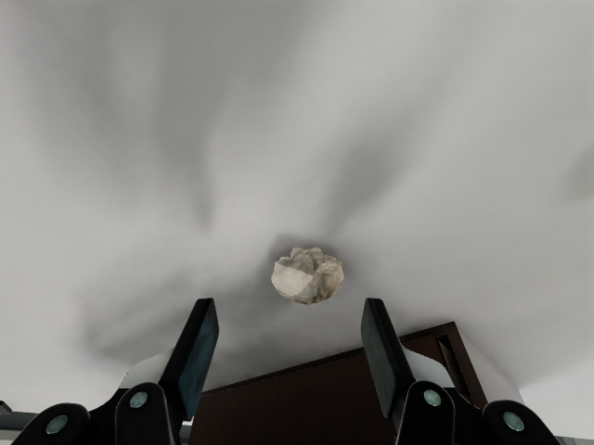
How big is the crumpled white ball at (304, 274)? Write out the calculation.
Physical size: about 3.7 cm
Edge pixels: (279, 259), (335, 292)
Apparent size = sqrt((335 - 279)^2 + (292 - 259)^2) = 65 px
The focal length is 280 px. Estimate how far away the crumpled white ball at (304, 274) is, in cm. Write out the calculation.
Depth = focal length * physical size / apparent size = 280 * 3.7 / 65 = 15.9 cm
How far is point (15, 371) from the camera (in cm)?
32.7
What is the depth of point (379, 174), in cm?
13.0
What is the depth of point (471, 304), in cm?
21.5
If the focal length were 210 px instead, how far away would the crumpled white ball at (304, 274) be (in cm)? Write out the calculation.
Depth = focal length * physical size / apparent size = 210 * 3.7 / 65 = 12.0 cm
